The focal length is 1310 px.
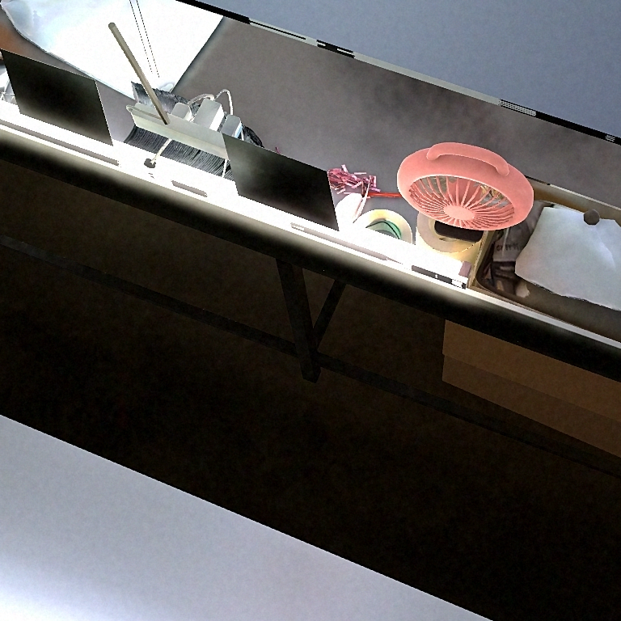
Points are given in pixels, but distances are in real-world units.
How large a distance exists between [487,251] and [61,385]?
1.496 m

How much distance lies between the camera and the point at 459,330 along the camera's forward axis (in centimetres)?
301.0

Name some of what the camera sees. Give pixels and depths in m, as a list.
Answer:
- pink desk fan (428,183): 2.347 m
- white sheet (591,275): 2.434 m

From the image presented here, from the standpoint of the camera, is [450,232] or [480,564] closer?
[450,232]

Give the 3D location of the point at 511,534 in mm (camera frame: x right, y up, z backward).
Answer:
(514, -572, -3343)

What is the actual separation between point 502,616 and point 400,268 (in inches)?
47.85

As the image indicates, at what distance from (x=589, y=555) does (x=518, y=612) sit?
0.764 feet

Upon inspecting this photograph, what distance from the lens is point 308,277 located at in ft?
11.880

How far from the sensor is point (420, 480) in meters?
3.405

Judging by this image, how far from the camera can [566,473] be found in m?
3.388

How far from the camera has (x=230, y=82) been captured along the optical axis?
2799 millimetres

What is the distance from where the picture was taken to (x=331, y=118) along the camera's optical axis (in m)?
2.753

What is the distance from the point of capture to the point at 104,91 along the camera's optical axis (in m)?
2.810

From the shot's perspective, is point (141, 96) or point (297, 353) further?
point (297, 353)

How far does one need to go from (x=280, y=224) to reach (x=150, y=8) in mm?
671

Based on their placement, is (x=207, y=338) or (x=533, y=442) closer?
(x=533, y=442)

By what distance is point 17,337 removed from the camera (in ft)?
11.857

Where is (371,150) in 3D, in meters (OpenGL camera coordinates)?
(0.127, 0.333, -2.721)
